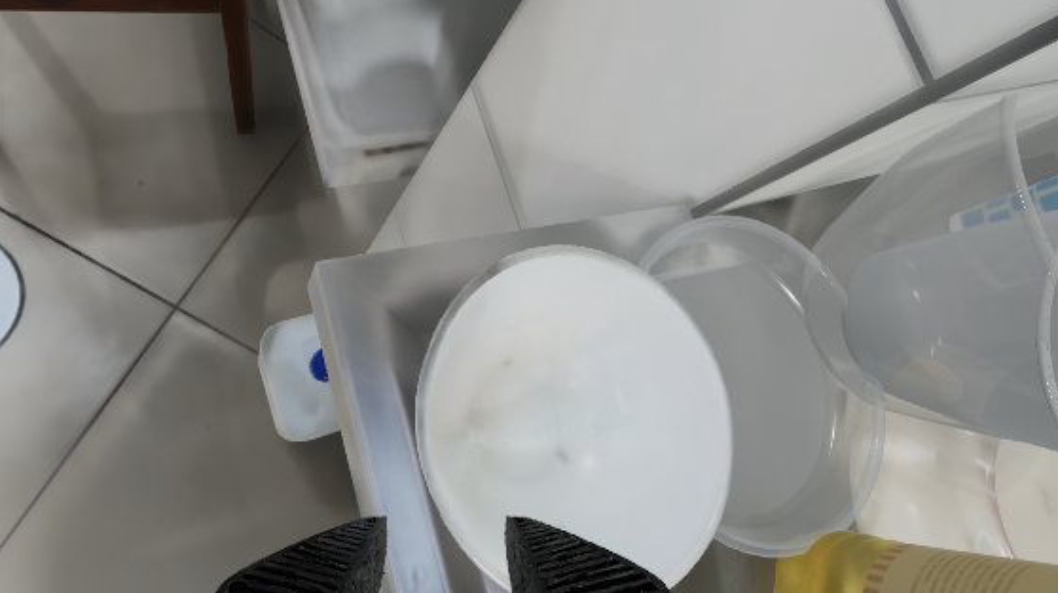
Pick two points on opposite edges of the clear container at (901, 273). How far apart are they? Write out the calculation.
True size ≈ 14.9 cm
Edges: (931, 136), (931, 422)
Apparent size = 422 − 136 = 286 px
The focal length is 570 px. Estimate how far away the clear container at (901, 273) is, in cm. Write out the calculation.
Distance from the camera = focal length × true size ÷ apparent size = 570 × 14.9 ÷ 286 = 29.7 cm
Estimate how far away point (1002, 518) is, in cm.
31.3
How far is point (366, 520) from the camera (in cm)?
15.4
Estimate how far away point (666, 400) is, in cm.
25.9
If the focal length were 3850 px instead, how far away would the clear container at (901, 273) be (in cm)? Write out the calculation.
Distance from the camera = focal length × true size ÷ apparent size = 3850 × 14.9 ÷ 286 = 200.6 cm
